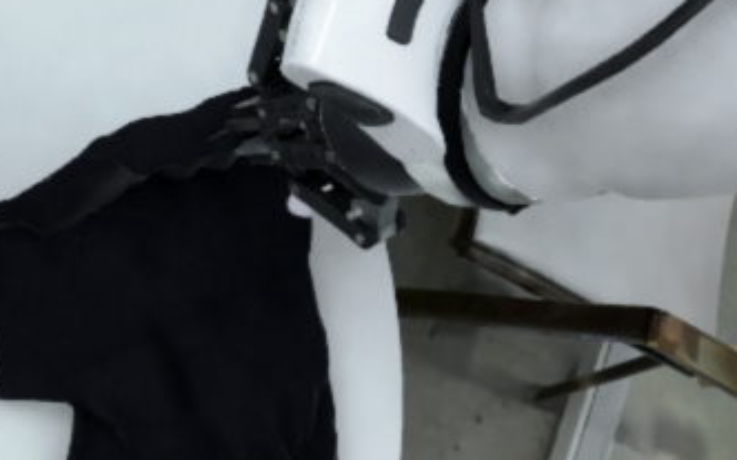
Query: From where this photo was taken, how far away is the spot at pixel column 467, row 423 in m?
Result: ~1.65 meters
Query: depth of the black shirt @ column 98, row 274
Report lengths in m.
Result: ~0.65 meters
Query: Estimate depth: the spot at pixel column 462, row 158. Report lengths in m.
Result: ~0.38 meters
